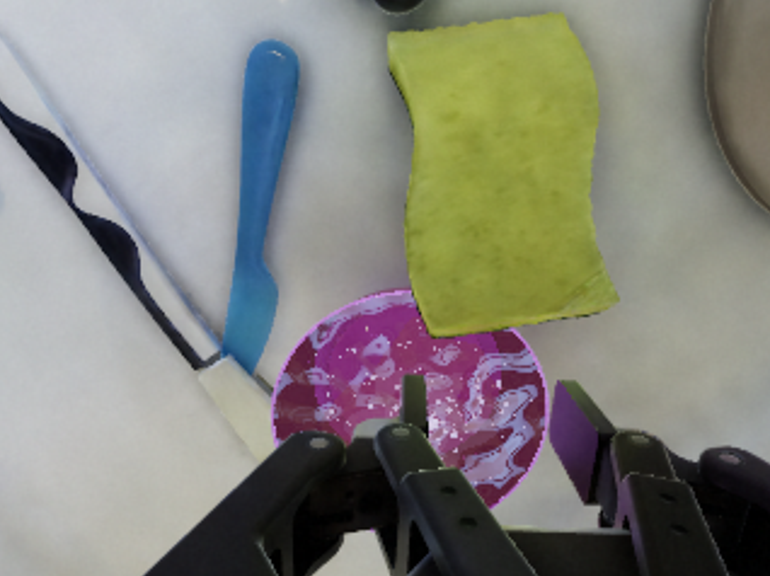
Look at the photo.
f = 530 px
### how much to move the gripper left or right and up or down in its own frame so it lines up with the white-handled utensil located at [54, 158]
173 millimetres to the left, 77 millimetres up

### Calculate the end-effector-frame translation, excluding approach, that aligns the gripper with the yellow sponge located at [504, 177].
11 millimetres to the right, 70 millimetres up

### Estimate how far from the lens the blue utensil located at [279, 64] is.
214 millimetres

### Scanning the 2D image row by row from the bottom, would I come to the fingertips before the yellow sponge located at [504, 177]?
yes

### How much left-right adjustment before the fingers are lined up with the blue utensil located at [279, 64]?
76 millimetres to the left

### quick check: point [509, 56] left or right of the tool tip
right

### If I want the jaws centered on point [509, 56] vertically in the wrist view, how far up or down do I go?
113 millimetres up

